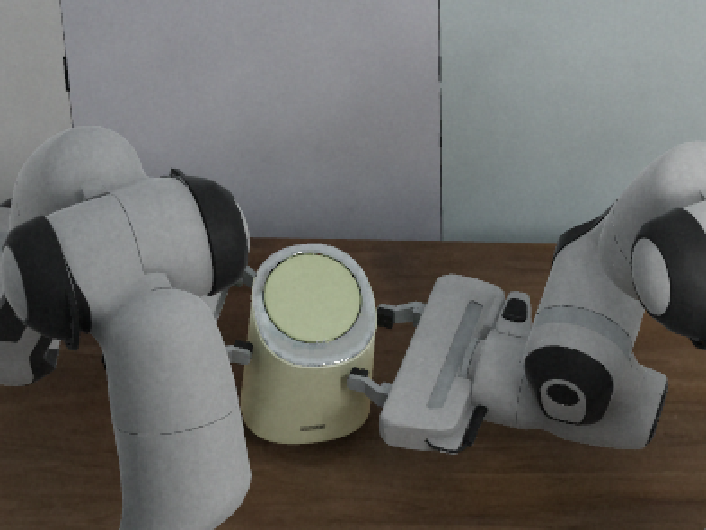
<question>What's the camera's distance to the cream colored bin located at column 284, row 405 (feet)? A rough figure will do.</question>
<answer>14</answer>
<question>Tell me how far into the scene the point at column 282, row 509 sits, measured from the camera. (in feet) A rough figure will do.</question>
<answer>14</answer>
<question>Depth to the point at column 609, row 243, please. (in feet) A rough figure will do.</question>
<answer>13</answer>
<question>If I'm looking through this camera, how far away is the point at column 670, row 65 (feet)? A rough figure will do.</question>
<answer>14</answer>
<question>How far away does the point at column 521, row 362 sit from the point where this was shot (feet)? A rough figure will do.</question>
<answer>14</answer>
